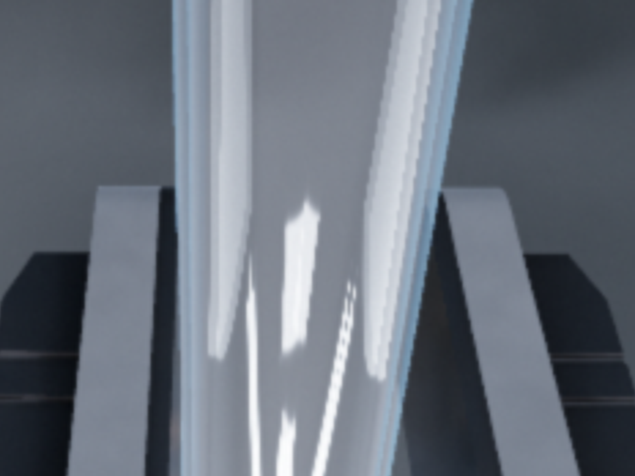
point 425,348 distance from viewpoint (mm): 106
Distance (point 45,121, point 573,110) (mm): 53
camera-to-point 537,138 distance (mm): 138
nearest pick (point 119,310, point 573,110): point 119,310
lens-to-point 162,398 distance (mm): 90
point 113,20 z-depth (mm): 124
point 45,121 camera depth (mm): 133
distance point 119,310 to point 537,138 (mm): 58
